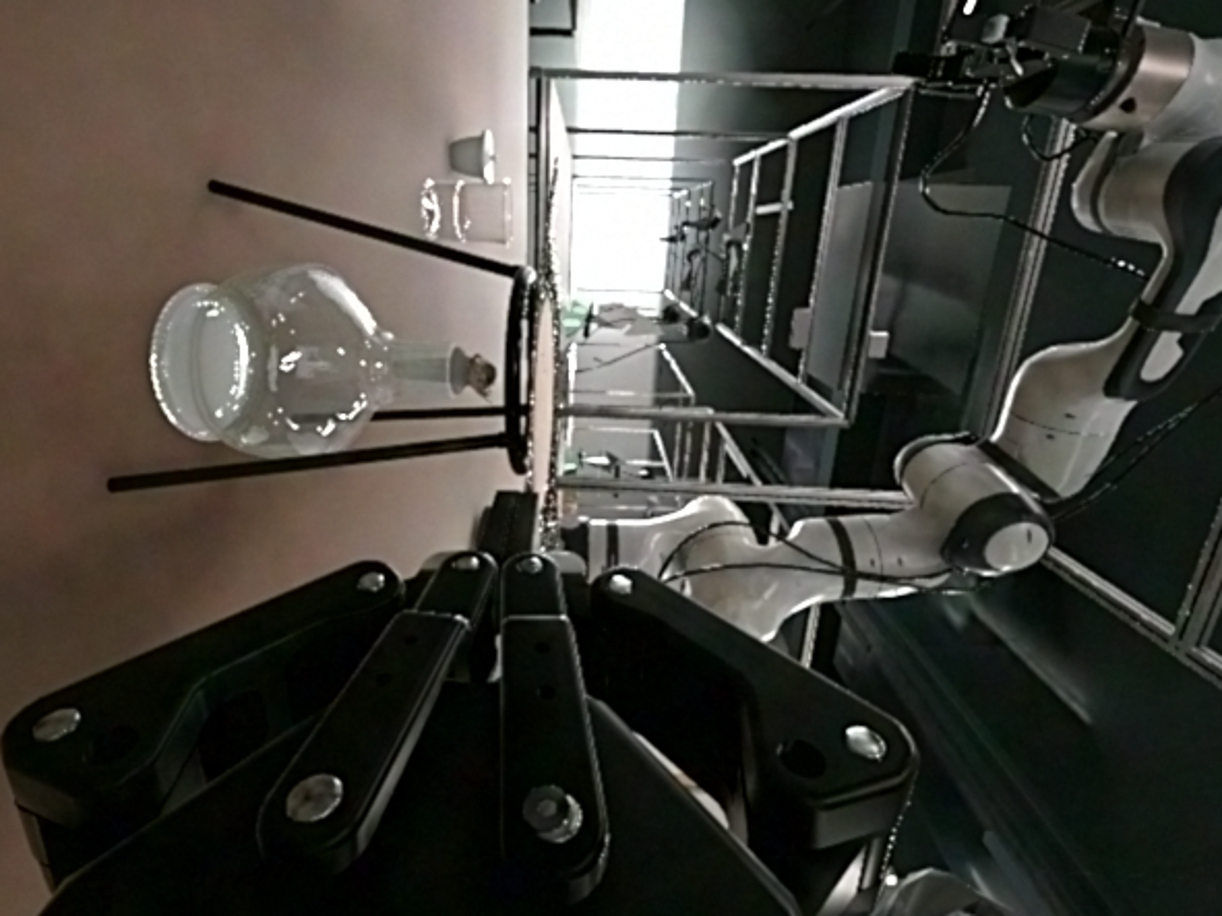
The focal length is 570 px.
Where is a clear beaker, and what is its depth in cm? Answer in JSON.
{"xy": [449, 222], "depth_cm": 50.2}
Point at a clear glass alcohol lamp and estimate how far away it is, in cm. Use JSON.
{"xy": [292, 381], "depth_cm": 18.6}
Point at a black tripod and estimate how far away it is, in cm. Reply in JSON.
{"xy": [513, 406], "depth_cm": 18.9}
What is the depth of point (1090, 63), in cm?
52.2
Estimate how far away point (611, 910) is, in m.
0.060
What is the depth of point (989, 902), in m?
0.107
